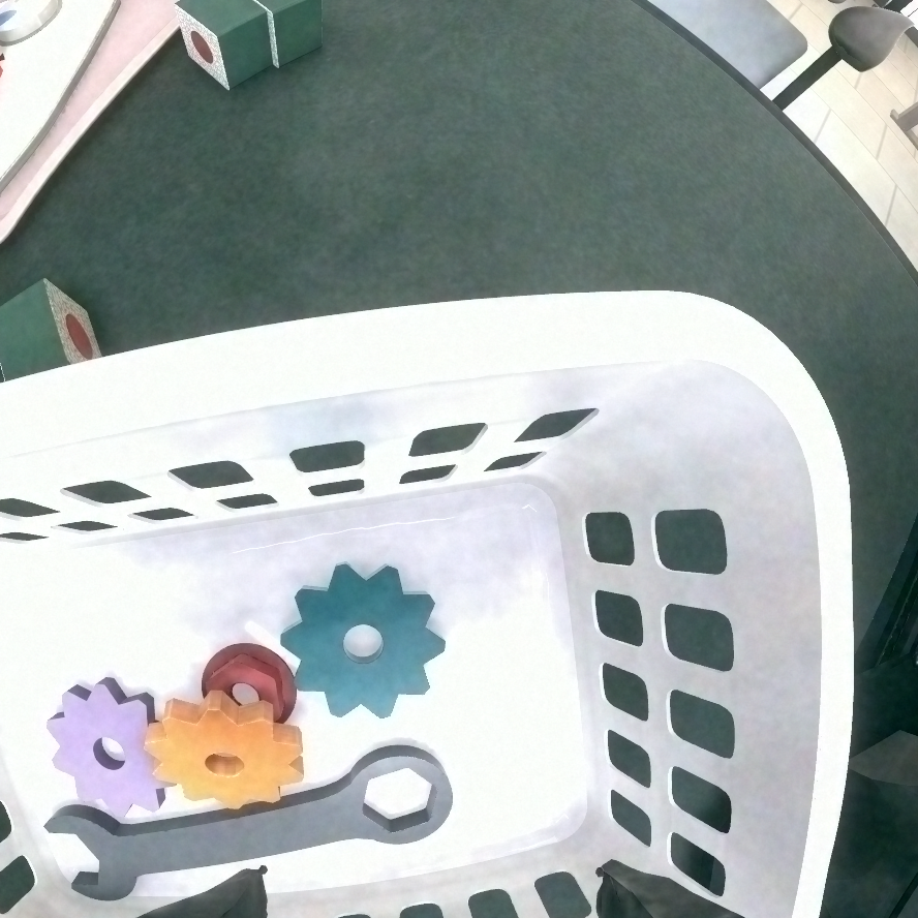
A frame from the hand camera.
**What 3D move, in the hand's own frame, puts the fingertips on the teal gear at pixel (404, 672)?**
Left by 7 mm, then up by 8 mm, then forward by 88 mm.

**How far is the surface at (395, 417) from where the fingertips are?
a. 90 mm
b. 51 mm**
a.

**The white toy iron at pixel (6, 97): lateral and vertical shift needed to align the TCP?
a. right by 176 mm, then down by 236 mm
b. left by 176 mm, then down by 236 mm
c. right by 176 mm, then up by 236 mm
d. left by 176 mm, then up by 236 mm**
d.

**sideways move needed to align with the orange gear at pixel (261, 760)?
a. left by 53 mm
b. right by 53 mm**
a.

**By how much should the gripper move forward to bring its tips level with the toy spanner?
a. 39 mm
b. 71 mm**
b.

